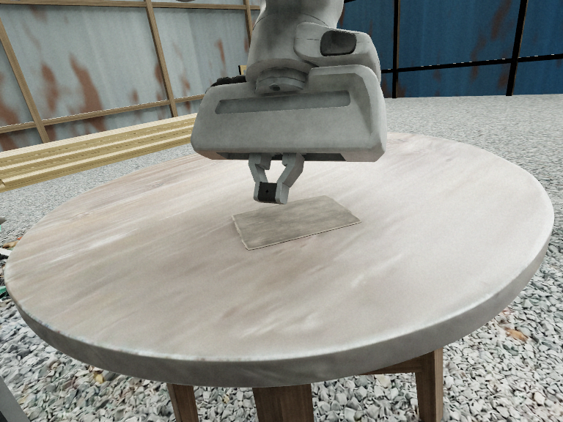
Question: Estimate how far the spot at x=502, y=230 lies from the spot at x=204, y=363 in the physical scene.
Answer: 253 millimetres

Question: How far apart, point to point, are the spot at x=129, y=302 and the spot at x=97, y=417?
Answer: 727 millimetres

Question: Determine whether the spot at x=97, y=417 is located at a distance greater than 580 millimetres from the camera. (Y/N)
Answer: Y

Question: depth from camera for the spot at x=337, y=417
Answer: 675 millimetres

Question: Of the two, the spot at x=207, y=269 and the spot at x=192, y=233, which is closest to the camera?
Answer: The spot at x=207, y=269

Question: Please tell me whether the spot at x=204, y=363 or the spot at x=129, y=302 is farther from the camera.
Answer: The spot at x=129, y=302

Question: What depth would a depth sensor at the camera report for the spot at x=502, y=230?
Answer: 270 millimetres

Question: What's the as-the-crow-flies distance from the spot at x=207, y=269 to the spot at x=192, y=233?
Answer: 72 millimetres

